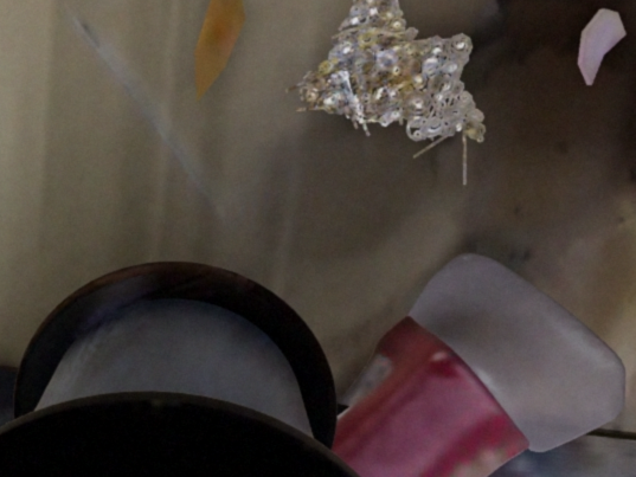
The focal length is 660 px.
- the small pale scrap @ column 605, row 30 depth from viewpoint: 230 mm
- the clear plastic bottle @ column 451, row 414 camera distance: 180 mm
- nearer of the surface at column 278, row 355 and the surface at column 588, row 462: The surface at column 278, row 355
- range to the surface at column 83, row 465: 74 mm
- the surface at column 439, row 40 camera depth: 225 mm
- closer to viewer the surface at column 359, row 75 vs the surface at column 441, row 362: The surface at column 441, row 362
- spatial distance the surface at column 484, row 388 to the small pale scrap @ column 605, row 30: 127 mm
